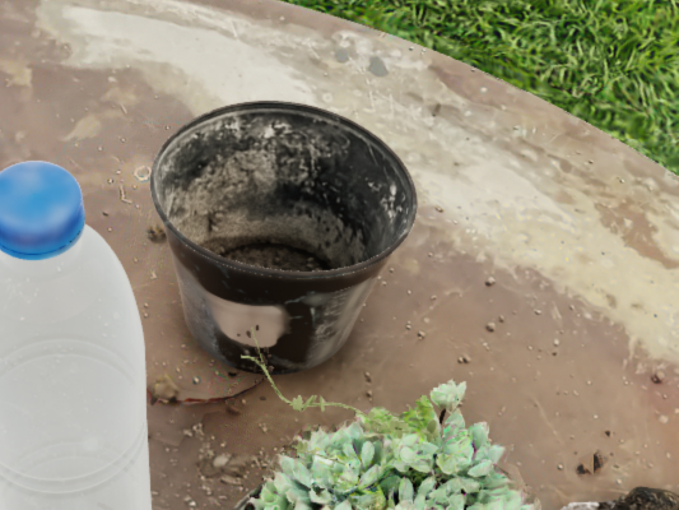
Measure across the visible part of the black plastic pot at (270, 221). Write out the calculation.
Real span: about 13.0 cm
Opposite edges: (196, 341), (331, 112)
Span in the image = sqrt((331 - 196)^2 + (341 - 112)^2) = 266 px
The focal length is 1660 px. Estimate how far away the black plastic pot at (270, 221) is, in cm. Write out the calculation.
Depth = focal length * real span / span in the image = 1660 * 13.0 / 266 = 81.1 cm
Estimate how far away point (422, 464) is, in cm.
61.4
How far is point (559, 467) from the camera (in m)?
0.782
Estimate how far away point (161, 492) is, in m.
0.763
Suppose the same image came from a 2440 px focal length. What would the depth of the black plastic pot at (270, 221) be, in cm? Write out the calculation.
Depth = focal length * real span / span in the image = 2440 * 13.0 / 266 = 119.2 cm
